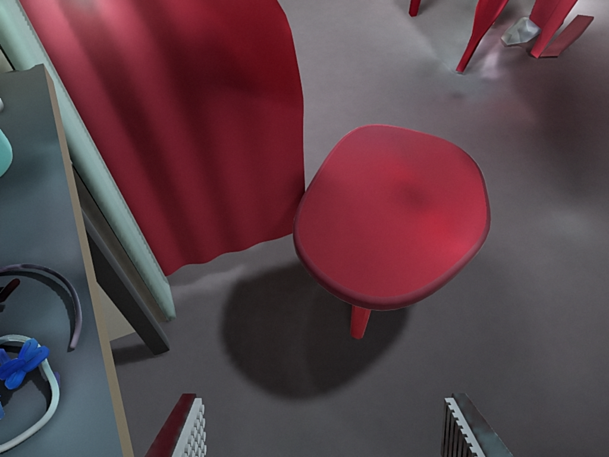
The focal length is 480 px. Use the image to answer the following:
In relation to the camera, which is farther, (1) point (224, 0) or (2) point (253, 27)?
(2) point (253, 27)

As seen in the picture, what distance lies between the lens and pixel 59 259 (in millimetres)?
429

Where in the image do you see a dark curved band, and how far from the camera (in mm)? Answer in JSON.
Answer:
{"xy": [18, 266], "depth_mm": 415}

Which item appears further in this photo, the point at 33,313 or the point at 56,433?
the point at 33,313

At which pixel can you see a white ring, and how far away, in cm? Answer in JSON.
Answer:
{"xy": [53, 388], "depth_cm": 35.3}

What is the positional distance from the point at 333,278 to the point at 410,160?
0.332 metres

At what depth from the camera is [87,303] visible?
0.403 metres

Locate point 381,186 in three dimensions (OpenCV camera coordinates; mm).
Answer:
(158, -86, 973)

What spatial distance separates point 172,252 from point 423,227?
578 millimetres

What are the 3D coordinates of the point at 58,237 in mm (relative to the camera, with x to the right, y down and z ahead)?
(-229, 8, 443)

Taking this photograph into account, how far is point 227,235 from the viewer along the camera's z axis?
3.744 feet

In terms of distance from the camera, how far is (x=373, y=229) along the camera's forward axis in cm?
91.4

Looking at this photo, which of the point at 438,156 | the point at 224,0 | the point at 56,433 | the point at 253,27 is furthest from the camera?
the point at 438,156

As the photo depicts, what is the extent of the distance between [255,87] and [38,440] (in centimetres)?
63.5

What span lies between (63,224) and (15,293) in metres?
0.076

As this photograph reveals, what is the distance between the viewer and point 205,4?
0.686m

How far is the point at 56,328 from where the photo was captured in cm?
39.1

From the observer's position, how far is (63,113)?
2.185 feet

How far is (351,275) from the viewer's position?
0.858m
